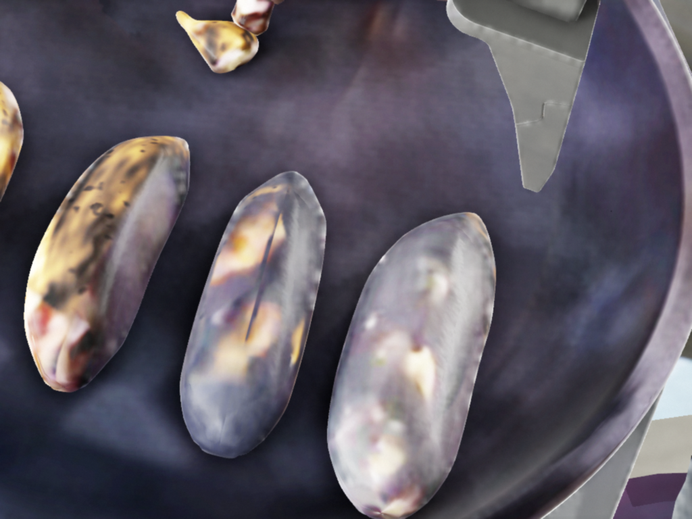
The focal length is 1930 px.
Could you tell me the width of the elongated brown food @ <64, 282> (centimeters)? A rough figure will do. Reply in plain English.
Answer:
3 centimetres
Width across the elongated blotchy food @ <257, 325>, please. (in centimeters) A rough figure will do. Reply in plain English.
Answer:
Looks like 3 centimetres.
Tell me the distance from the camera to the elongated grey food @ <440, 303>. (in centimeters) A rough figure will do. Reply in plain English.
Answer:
47 centimetres or so.
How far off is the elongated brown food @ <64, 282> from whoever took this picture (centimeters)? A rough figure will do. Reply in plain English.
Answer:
Looks like 46 centimetres.
